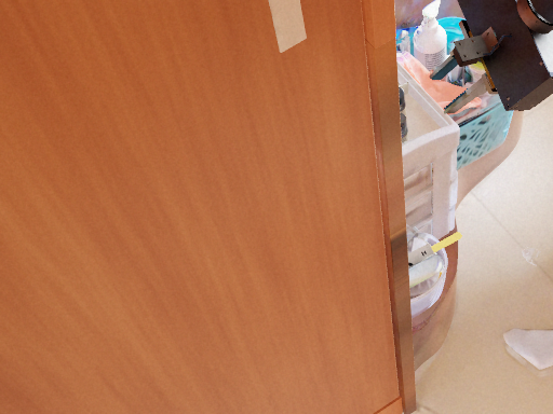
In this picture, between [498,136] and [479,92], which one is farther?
[498,136]

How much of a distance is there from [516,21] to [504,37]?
0.024 m

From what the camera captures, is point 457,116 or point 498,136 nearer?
point 457,116

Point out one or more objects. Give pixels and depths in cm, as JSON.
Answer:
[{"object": "white scrap", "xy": [530, 346], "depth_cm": 142.3}, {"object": "yellow stick", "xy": [435, 249], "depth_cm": 130.0}]

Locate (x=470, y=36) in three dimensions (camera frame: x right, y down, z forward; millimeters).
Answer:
(228, -202, 1076)

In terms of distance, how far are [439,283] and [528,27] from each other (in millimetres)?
415

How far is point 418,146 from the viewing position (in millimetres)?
1157

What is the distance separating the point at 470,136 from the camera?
4.535 ft

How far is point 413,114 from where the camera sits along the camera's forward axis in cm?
123.5

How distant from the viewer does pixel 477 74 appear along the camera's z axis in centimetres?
133.7

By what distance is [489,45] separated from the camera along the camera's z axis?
1044mm

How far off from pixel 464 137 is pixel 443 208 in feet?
0.398

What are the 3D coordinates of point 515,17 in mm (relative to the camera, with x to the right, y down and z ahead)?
(265, -210, 1011)

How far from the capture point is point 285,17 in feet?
2.015

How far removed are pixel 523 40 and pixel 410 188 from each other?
0.306m

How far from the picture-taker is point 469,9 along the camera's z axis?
1.068 meters

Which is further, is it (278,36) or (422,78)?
(422,78)

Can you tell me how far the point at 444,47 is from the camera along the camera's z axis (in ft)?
4.619
